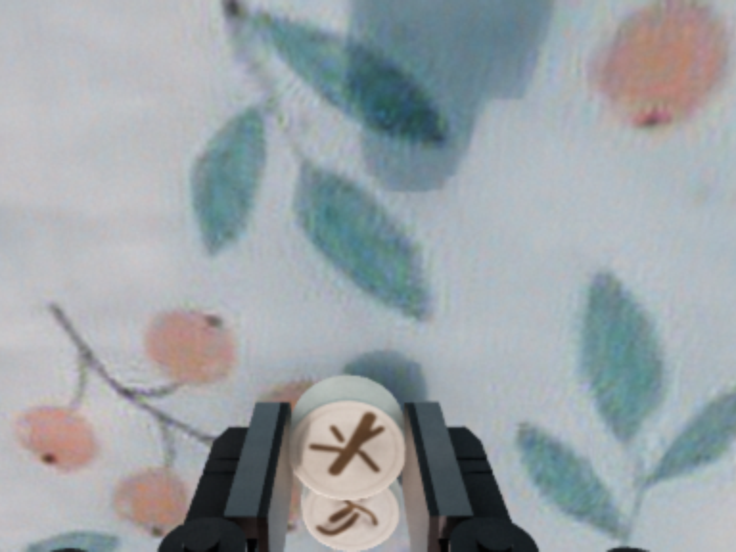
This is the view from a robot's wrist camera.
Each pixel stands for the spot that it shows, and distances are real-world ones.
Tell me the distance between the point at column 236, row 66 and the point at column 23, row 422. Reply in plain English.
Around 10.2 centimetres.
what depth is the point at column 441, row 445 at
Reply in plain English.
11.2 centimetres from the camera.
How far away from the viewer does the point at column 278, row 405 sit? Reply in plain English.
I'd say 12.4 centimetres.
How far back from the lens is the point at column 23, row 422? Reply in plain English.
Around 15.4 centimetres.
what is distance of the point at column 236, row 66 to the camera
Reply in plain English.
Roughly 13.0 centimetres.
